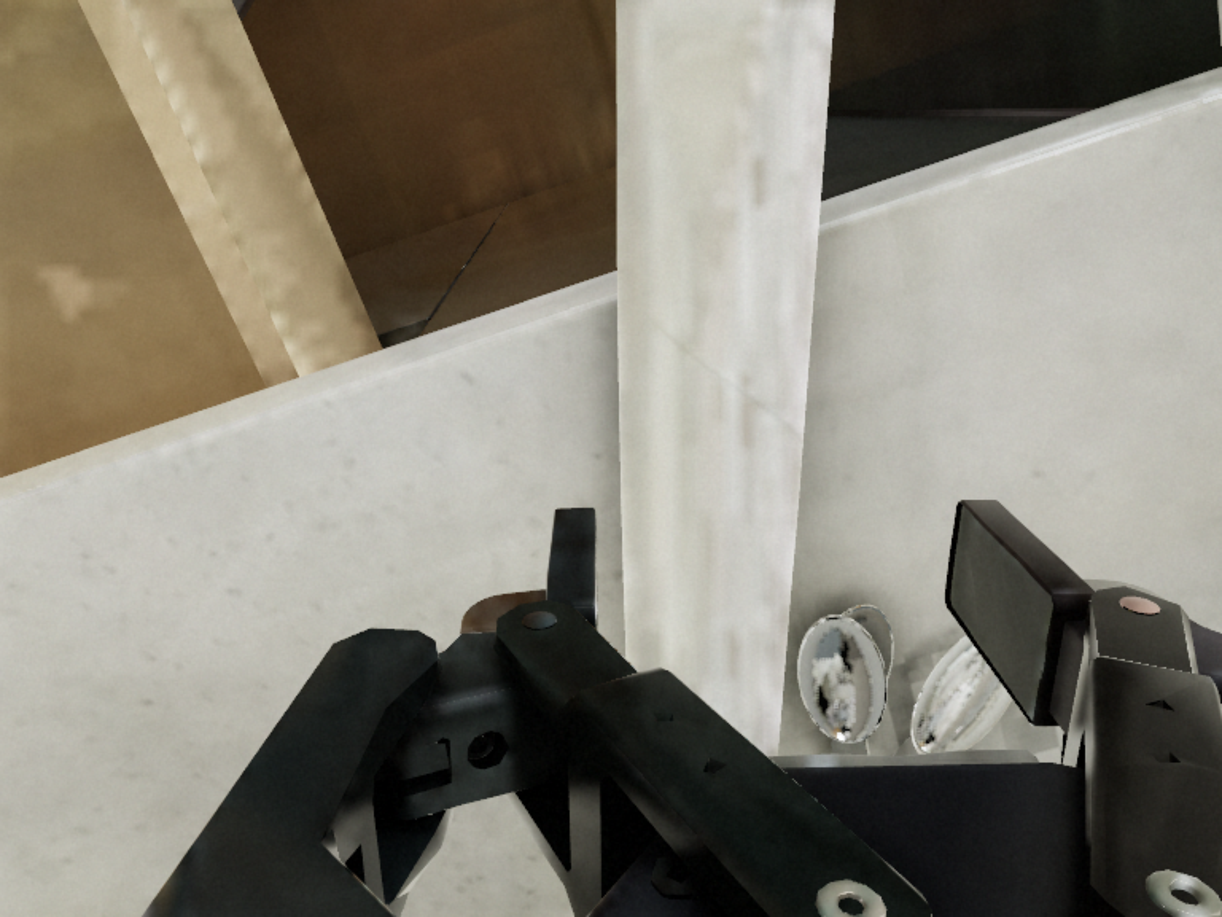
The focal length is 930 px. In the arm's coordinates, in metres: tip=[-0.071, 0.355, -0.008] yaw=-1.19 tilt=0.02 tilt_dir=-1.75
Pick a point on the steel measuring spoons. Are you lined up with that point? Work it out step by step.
Steel measuring spoons: pixel (850, 671)
Going straight down, the gripper lands at: (729, 461)
Offset right in the image ≈ 0.046 m
Offset up in the image ≈ -0.082 m
Image right, in the arm's axes = (cos(yaw), sin(yaw)) = (cos(-1.19), sin(-1.19)) = (0.372, -0.928)
Image up, in the arm's axes = (-sin(yaw), cos(yaw)) = (0.928, 0.372)
Move = offset right · image right + offset up · image up = 0.046 · (0.372, -0.928) + (-0.082) · (0.928, 0.372) = (-0.059, -0.073) m
Target = tip + move = (-0.071, 0.355) + (-0.059, -0.073) = (-0.130, 0.282) m
Length of the move = √((-0.059)² + (-0.073)²) = 0.094 m
Lined up (within 0.02 m)? 0.094 ≥ 0.02, so no
